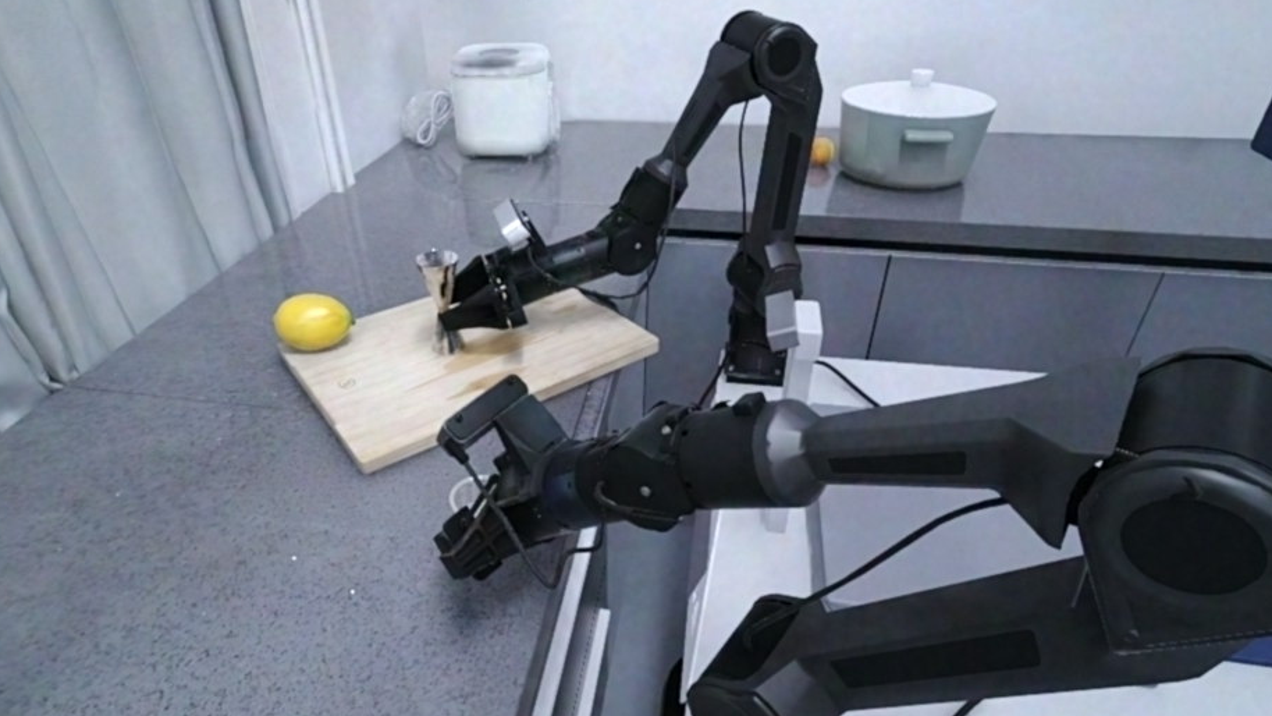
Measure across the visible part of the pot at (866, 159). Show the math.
Real size: about 12.7 cm
Edge pixels: (912, 189), (917, 117)
Apparent size = sqrt((917 - 912)^2 + (189 - 117)^2) = 72 px
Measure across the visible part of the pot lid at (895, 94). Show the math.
Real size: about 24.5 cm
Edge pixels: (841, 94), (985, 94)
Apparent size = 985 - 841 = 144 px
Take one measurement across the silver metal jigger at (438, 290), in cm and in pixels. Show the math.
Real size: about 12.0 cm
Edge pixels: (435, 250), (445, 355)
Apparent size = sqrt((445 - 435)^2 + (355 - 250)^2) = 105 px
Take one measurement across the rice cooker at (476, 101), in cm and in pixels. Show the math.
Real size: about 32.7 cm
Edge pixels: (409, 101), (557, 101)
Apparent size = 557 - 409 = 148 px
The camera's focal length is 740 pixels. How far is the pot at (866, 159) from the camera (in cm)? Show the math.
Depth = focal length * real size / apparent size = 740 * 12.7 / 72 = 130.5 cm
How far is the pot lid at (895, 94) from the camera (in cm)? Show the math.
Depth = focal length * real size / apparent size = 740 * 24.5 / 144 = 125.9 cm
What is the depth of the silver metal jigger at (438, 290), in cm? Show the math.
Depth = focal length * real size / apparent size = 740 * 12.0 / 105 = 84.6 cm
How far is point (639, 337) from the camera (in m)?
0.889
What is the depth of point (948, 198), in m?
1.298
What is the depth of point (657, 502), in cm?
41.9
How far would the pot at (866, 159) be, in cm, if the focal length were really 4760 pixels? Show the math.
Depth = focal length * real size / apparent size = 4760 * 12.7 / 72 = 839.6 cm
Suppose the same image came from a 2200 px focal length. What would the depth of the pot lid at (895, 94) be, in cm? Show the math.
Depth = focal length * real size / apparent size = 2200 * 24.5 / 144 = 374.3 cm
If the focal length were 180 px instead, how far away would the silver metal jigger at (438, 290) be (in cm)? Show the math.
Depth = focal length * real size / apparent size = 180 * 12.0 / 105 = 20.6 cm
